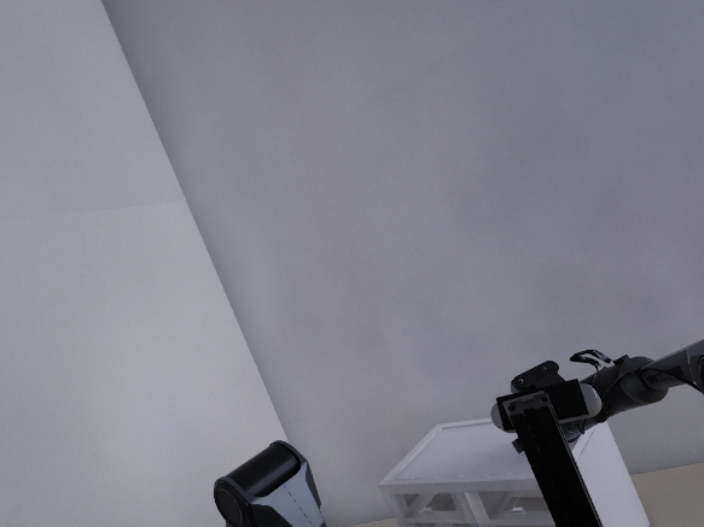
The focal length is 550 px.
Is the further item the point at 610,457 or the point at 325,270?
the point at 325,270

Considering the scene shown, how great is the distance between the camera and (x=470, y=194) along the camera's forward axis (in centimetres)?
121.2

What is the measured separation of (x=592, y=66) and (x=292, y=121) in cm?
63.5

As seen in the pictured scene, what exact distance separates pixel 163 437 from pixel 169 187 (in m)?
0.645

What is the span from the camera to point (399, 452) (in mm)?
1359

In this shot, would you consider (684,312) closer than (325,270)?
Yes

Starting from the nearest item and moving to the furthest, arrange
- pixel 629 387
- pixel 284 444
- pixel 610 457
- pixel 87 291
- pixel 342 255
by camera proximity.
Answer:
1. pixel 284 444
2. pixel 629 387
3. pixel 610 457
4. pixel 87 291
5. pixel 342 255

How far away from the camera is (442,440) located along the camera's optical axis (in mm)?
1132

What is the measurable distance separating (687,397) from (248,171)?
107.2 centimetres

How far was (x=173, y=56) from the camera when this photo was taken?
4.602 ft

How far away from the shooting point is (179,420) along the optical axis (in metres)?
1.155

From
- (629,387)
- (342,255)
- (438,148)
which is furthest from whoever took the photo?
(342,255)

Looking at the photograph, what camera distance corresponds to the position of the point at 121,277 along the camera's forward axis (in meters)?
1.158

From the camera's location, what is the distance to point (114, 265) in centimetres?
115.2

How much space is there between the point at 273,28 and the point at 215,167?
0.360 metres

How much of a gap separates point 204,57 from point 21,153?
0.523m

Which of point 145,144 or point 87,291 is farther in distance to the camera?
point 145,144

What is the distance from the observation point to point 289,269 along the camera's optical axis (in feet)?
4.541

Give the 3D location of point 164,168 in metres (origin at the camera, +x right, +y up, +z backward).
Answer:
(-0.493, 0.250, -1.429)

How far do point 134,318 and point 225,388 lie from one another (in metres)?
0.298

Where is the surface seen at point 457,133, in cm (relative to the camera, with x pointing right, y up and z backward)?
(21.9, 27.5, -120.2)

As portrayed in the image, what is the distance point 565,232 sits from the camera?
116.2cm

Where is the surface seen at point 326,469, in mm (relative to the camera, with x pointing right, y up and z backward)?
(-69, -543, -1436)
